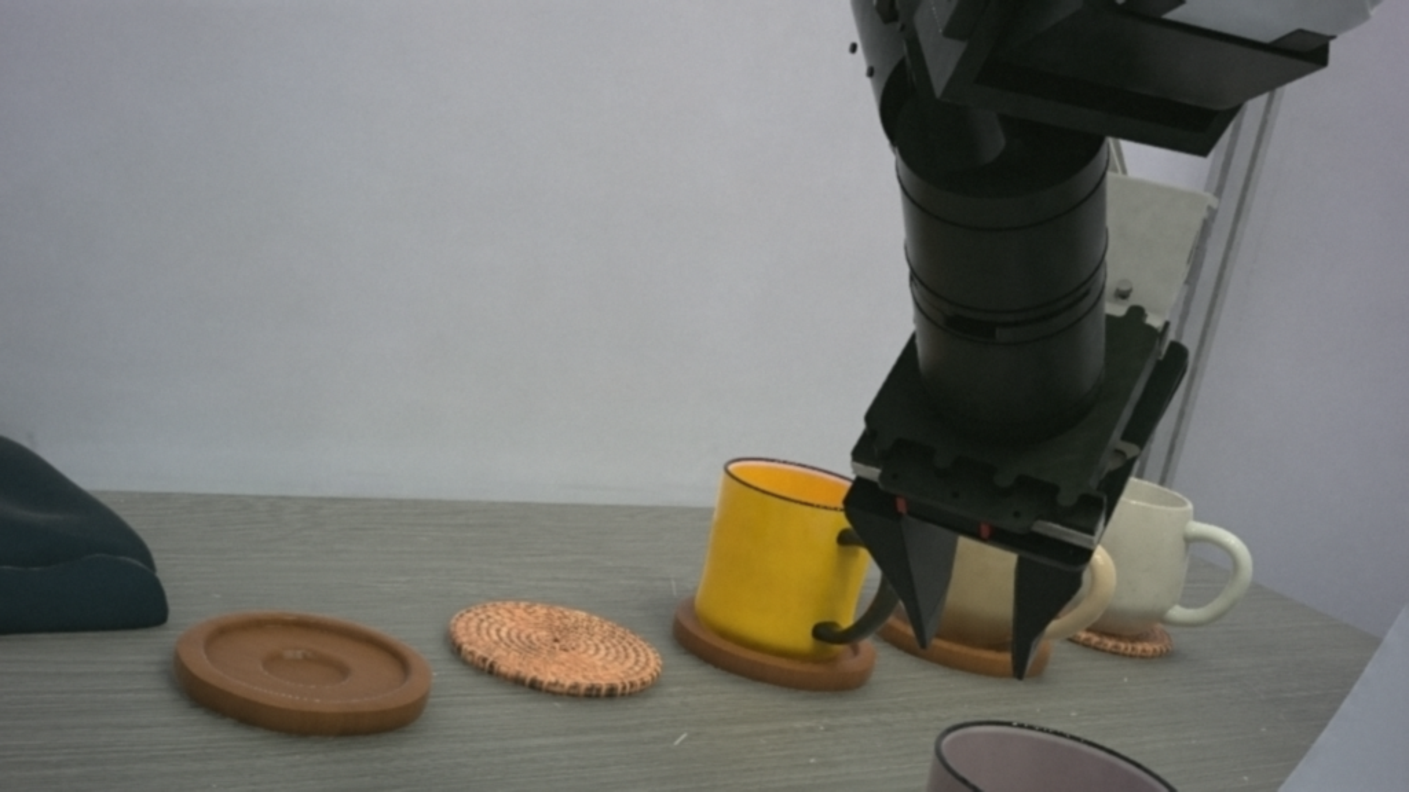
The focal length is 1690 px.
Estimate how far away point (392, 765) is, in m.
0.669
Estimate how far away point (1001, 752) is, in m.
0.610
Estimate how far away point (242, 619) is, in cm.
74.8
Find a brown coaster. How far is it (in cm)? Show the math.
Pixel: (311, 667)
Edges: (172, 659), (430, 688)
Apparent size = √((430 − 172)² + (688 − 659)²) = 260 px
Actual size ≈ 10.6 cm
Depth = focal length × actual size ÷ apparent size = 1690 × 10.6 ÷ 260 = 68.9 cm
